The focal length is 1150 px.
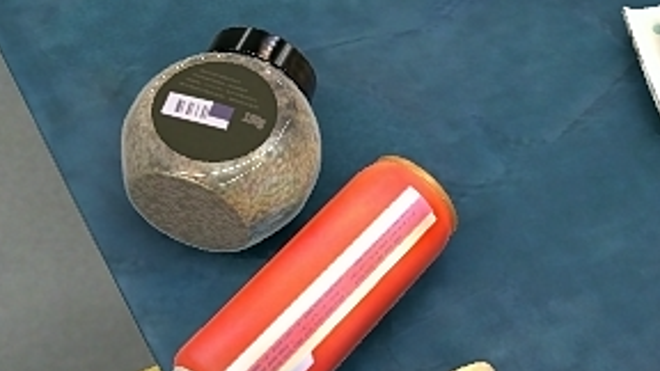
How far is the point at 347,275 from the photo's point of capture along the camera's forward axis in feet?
1.71

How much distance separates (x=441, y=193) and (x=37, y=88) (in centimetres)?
23.8

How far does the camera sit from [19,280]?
1.38 metres

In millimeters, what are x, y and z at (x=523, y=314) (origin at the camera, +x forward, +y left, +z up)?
(570, -96, -64)

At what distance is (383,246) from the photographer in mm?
530

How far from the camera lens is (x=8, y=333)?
1.35 m

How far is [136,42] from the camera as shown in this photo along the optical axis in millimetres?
660

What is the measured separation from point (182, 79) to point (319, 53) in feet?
0.39

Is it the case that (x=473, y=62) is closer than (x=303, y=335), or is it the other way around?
(x=303, y=335)

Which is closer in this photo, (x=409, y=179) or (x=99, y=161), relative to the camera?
(x=409, y=179)

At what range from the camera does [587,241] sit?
594 mm

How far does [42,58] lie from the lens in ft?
2.14

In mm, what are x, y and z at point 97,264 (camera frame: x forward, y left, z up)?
(1395, 274, -93)

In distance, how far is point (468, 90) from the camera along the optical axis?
0.65 meters

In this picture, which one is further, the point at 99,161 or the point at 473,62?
the point at 473,62

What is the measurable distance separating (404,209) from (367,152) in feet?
0.29

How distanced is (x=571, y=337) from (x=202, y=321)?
18.0cm
